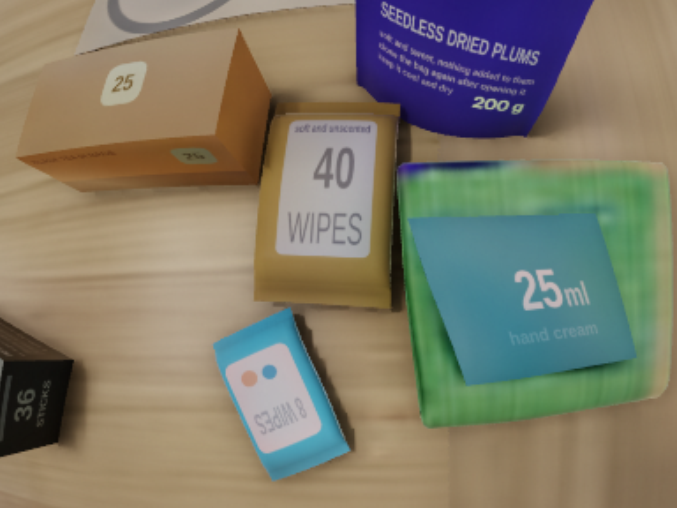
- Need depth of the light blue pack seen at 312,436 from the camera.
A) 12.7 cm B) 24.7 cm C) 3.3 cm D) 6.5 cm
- B) 24.7 cm
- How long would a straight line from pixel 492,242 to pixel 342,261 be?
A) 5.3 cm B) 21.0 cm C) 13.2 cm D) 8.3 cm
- D) 8.3 cm
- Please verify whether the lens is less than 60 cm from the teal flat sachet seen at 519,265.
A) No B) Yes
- B) Yes
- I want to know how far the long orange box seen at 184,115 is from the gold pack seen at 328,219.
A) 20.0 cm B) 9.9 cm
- B) 9.9 cm
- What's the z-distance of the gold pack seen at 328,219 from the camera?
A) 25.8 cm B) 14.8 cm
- A) 25.8 cm
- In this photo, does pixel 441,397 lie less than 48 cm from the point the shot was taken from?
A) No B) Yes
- B) Yes
